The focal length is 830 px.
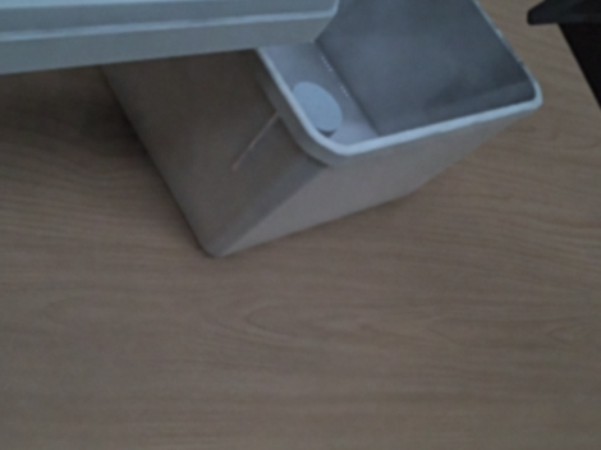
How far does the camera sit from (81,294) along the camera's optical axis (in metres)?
0.442

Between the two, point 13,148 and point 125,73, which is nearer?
point 13,148

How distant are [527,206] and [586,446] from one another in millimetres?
215

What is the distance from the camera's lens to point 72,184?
1.561 feet

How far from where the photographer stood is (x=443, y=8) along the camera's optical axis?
60.3cm

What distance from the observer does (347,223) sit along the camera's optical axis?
59.5 cm

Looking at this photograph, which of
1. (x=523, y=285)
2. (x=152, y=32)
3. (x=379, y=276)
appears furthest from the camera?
(x=523, y=285)

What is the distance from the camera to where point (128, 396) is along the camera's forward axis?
0.428m

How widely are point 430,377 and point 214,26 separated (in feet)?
1.068

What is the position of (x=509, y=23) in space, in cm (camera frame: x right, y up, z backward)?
(22.6, 21.9, -91.8)

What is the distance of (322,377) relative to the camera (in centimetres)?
50.9

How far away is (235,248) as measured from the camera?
50.6cm

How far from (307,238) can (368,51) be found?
175 mm

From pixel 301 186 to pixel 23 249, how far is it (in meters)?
0.152

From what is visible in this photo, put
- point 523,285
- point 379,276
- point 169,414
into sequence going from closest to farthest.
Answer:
point 169,414 → point 379,276 → point 523,285

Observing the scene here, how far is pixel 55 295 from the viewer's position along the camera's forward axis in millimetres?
433

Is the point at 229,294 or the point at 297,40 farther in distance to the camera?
the point at 229,294

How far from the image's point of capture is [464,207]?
687mm

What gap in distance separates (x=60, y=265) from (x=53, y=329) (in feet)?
0.127

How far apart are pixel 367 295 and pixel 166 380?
0.173 m

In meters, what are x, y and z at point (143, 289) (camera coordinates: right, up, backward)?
(-0.088, -0.036, -0.467)

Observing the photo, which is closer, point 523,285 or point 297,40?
point 297,40

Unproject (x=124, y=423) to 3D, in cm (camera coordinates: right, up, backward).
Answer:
(-8.9, -10.0, -41.9)
